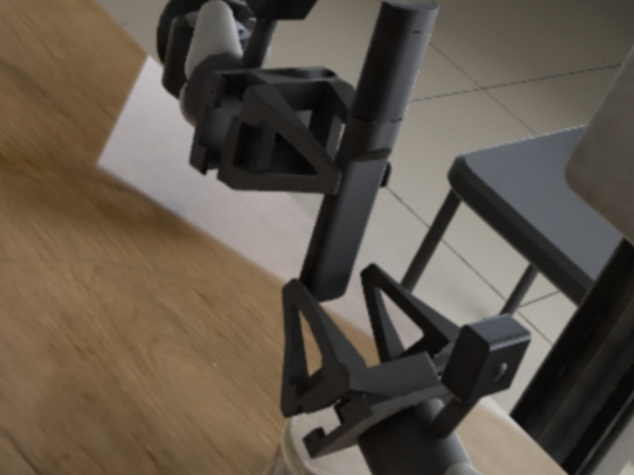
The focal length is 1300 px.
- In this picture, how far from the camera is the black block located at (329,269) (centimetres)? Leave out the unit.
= 80.6
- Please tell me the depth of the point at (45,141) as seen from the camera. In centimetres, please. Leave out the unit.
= 108.8
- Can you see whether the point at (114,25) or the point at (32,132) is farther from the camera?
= point at (114,25)
